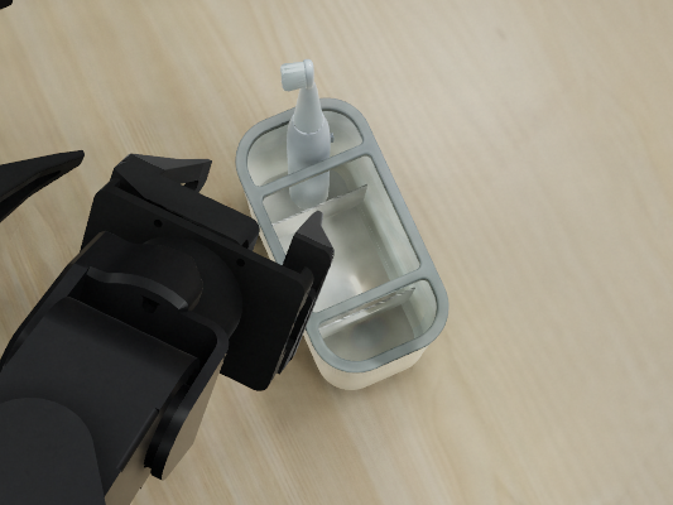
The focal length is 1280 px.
camera range to the white electric toothbrush seen at (303, 140) (cm): 67.1
pixel (575, 500) depth (cm): 77.4
farther item, pixel (145, 48) vs pixel (97, 434): pixel (145, 48)
the white electric toothbrush seen at (303, 140) ↔ pixel (659, 58) distance (cm): 28.9
measured depth of pixel (143, 498) (cm): 76.9
straight-line distance pixel (97, 434) to pixel (484, 321) (cm): 38.6
